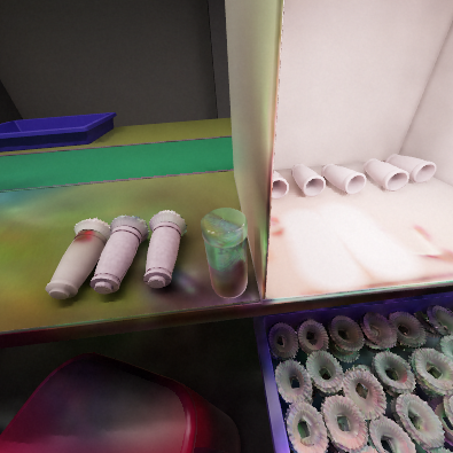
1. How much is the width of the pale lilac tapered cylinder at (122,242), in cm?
4.5 centimetres
